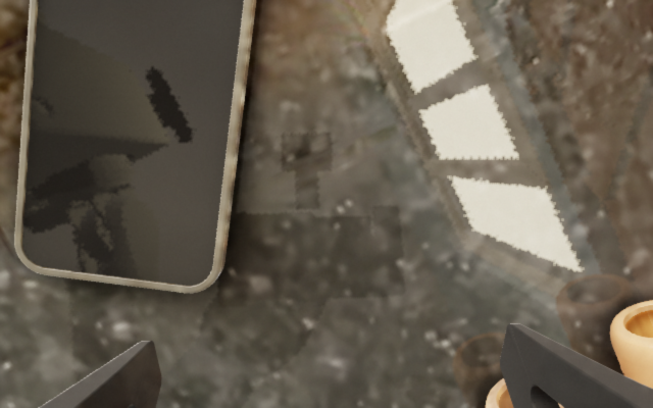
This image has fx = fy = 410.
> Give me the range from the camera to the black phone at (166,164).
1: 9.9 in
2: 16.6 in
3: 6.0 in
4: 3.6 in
3
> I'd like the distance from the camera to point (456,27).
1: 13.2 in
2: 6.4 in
2
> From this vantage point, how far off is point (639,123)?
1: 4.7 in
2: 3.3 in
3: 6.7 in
3
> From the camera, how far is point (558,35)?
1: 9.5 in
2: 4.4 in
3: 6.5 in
3
